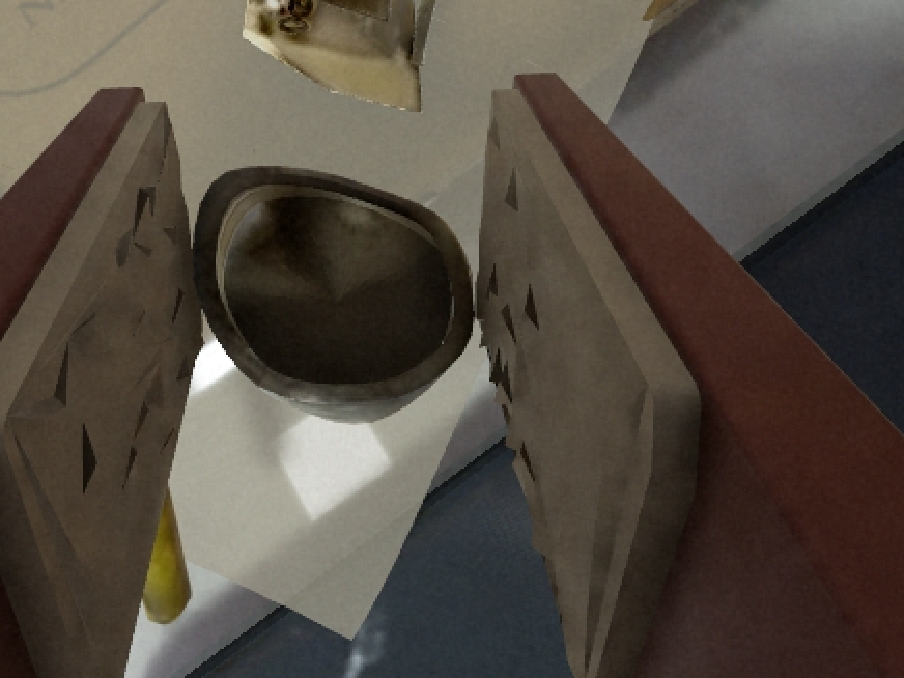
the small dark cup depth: 8 centimeters
